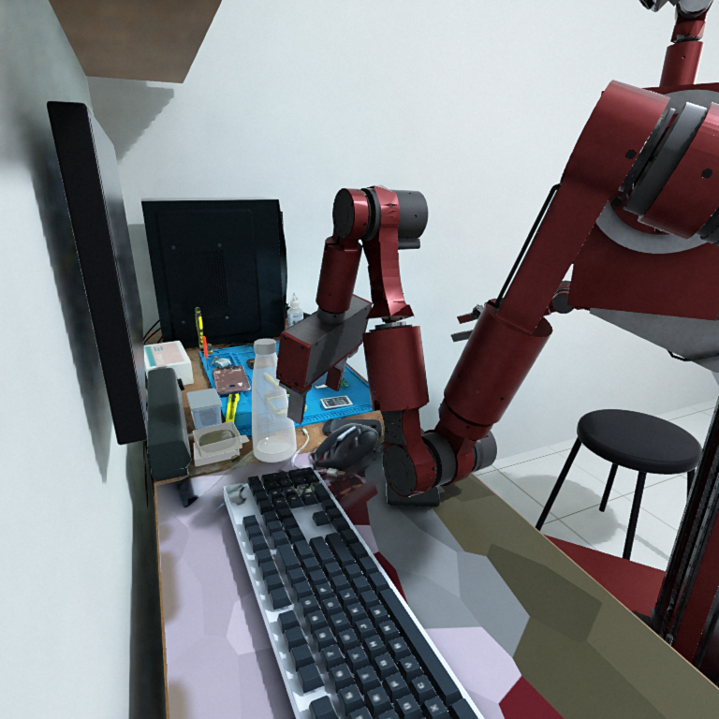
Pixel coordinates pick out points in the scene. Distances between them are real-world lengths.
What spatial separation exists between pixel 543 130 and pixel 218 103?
116.4cm

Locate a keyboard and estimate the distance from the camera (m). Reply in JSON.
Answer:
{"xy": [310, 607], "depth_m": 0.439}

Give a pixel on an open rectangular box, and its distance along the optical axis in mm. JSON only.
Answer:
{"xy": [208, 435], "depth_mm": 745}

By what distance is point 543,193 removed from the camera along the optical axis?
1817 millimetres

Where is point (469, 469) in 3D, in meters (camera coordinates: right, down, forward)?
(0.138, 0.138, 0.584)

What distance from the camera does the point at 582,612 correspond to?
18.65 inches

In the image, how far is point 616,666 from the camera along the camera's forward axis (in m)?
0.422

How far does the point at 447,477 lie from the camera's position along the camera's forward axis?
571 mm

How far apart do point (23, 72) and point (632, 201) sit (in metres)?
0.530

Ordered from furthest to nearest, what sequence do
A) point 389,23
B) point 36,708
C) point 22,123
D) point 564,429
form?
point 564,429, point 389,23, point 22,123, point 36,708

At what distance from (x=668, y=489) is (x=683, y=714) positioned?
77.49 inches

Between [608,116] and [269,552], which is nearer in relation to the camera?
[608,116]

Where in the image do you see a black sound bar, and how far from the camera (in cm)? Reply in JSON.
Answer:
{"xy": [172, 450], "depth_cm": 67.0}

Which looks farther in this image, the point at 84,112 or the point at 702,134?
the point at 84,112

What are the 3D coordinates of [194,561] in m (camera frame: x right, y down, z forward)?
(-0.190, 0.232, 0.536)

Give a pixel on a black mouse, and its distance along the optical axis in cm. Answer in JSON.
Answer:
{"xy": [344, 448], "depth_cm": 71.1}

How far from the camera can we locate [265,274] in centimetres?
121.0

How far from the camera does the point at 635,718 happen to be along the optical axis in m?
0.381

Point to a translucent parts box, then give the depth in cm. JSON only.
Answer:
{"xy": [211, 411], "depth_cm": 81.7}

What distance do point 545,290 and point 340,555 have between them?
34.7 cm

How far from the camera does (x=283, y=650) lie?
408mm

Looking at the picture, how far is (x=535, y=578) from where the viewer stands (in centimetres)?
51.5
